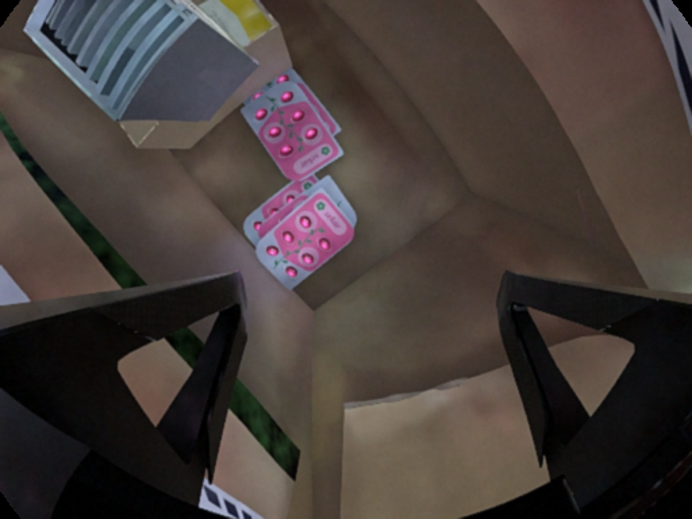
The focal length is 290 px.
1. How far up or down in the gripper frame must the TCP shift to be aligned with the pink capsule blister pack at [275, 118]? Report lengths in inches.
2.9 in up in the wrist view.
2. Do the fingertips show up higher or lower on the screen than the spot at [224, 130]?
In the 2D image, the fingertips appear lower than the spot at [224, 130].
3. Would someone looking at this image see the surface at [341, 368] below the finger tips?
Yes.
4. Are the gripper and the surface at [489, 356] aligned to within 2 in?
no
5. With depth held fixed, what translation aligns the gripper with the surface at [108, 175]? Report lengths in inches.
Adjust 7.4 in to the left and 1.5 in up.
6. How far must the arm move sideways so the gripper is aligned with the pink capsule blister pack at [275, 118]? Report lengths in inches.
It's 3.7 in to the left.
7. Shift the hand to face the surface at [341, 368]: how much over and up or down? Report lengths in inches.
Slide 0.5 in to the left and 5.5 in down.
